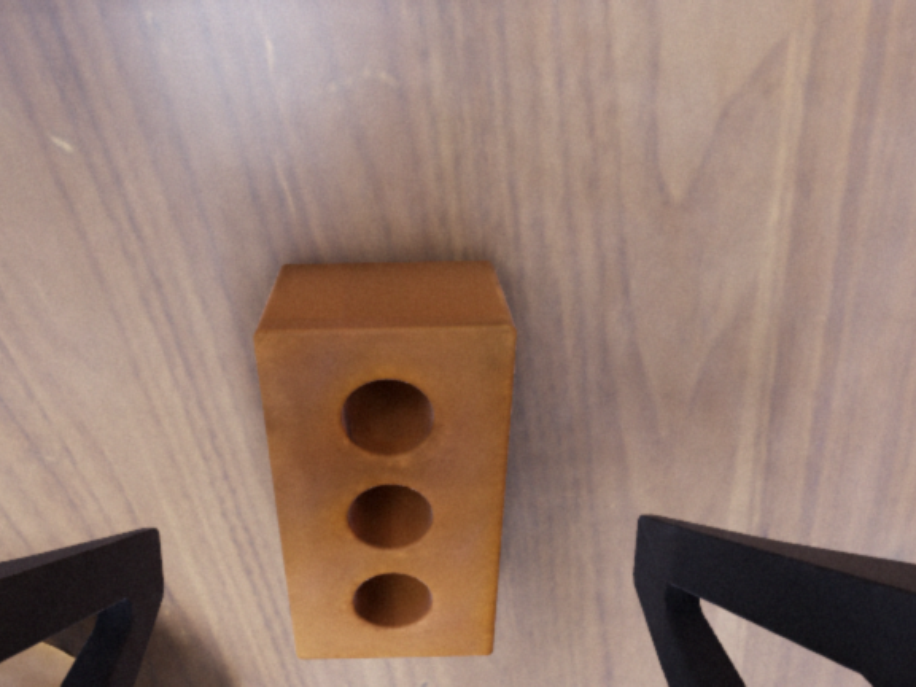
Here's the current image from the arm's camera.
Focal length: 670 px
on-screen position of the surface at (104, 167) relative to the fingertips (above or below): above
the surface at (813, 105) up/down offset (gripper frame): up: 9 cm
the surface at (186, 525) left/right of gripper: left
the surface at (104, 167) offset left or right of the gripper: left: 7 cm
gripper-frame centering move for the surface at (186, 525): left: 7 cm, down: 4 cm
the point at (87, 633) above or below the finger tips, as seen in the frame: below
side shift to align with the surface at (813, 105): right: 9 cm
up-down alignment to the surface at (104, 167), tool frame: up: 7 cm
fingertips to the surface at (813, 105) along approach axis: 5 cm
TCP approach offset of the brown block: 4 cm
